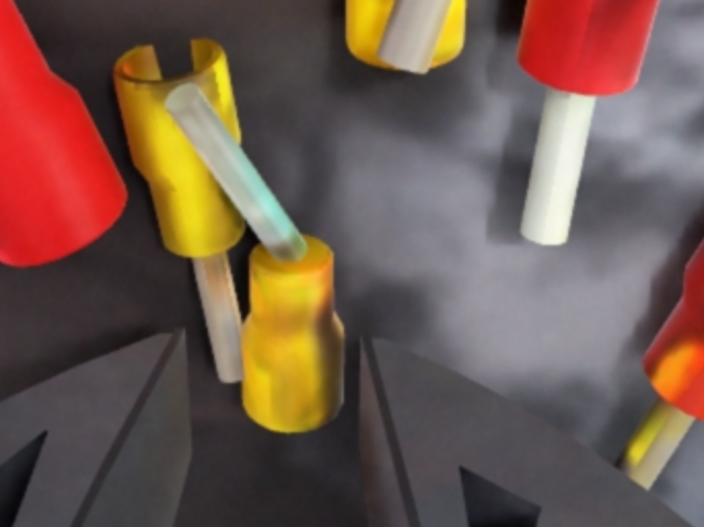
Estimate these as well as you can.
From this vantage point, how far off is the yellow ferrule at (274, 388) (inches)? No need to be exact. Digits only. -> 4
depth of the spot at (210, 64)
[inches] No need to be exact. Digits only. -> 4
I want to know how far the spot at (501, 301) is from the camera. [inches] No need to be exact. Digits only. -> 5
